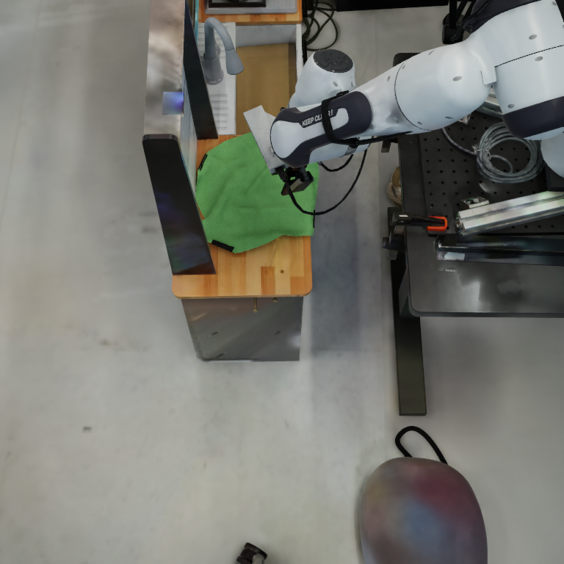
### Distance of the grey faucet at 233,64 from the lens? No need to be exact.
Around 1.8 m.

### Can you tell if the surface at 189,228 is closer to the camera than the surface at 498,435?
Yep.

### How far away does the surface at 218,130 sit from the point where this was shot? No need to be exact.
Around 1.9 m.

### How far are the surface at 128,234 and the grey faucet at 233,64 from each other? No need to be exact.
Around 0.8 m.

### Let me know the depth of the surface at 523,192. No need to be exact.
Around 1.7 m.

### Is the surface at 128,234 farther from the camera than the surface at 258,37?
Yep.

